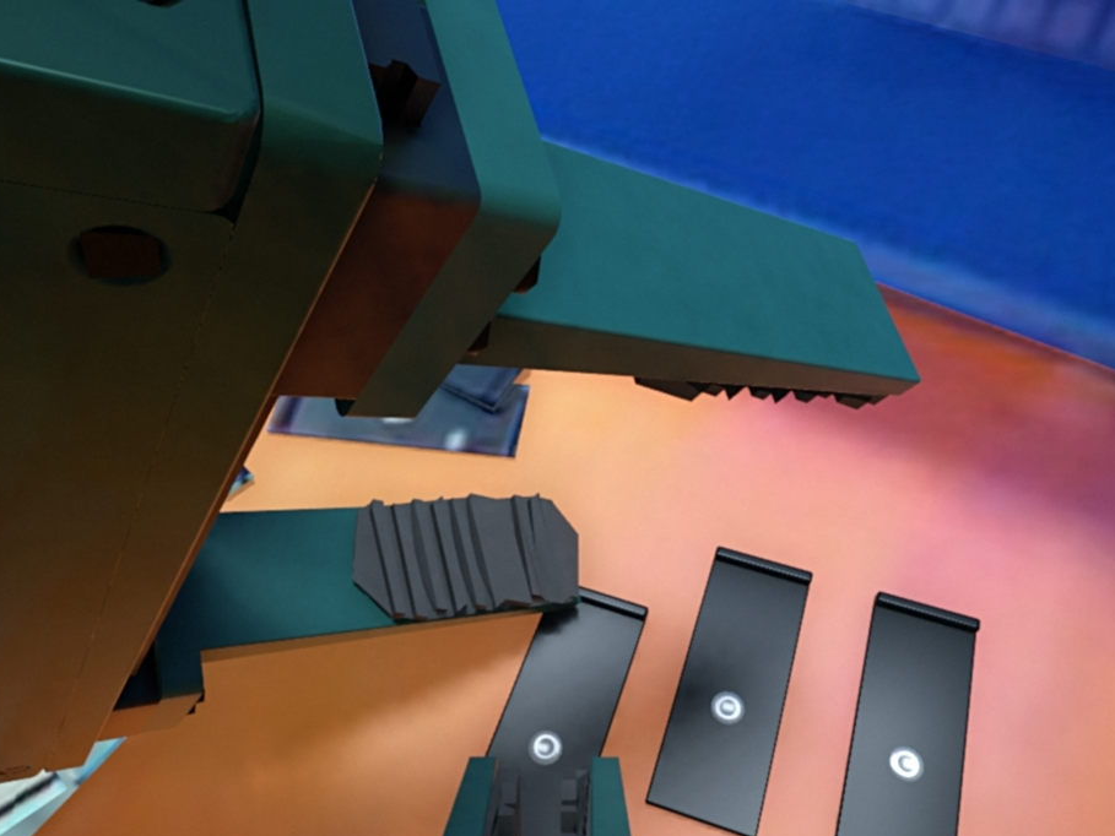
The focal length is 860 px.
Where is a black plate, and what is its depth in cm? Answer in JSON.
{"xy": [729, 688], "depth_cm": 17.7}
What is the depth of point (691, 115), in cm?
25.4
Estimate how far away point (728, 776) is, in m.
0.17
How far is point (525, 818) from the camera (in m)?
0.16
